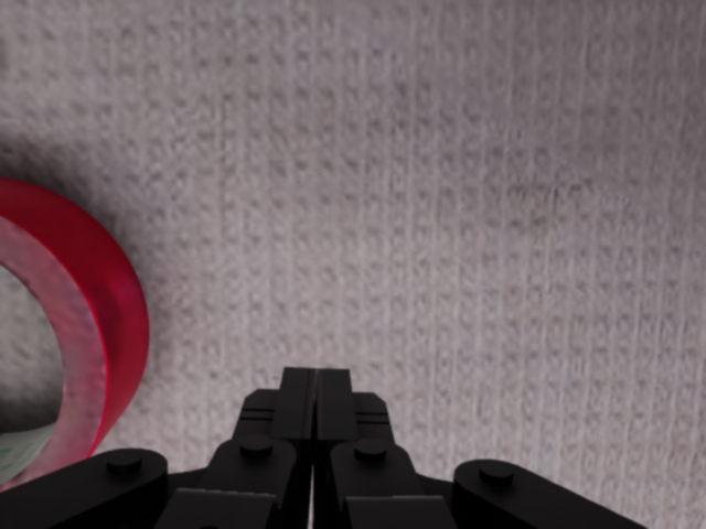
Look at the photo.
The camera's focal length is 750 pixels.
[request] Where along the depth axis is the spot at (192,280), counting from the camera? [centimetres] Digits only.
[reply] 24.5
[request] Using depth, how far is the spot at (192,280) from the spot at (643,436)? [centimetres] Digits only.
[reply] 16.4
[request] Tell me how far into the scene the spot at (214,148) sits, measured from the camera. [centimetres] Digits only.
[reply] 23.7
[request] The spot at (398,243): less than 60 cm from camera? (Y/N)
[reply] Y
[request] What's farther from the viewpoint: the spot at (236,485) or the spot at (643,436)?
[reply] spot at (643,436)
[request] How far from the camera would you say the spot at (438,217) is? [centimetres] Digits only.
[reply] 24.3
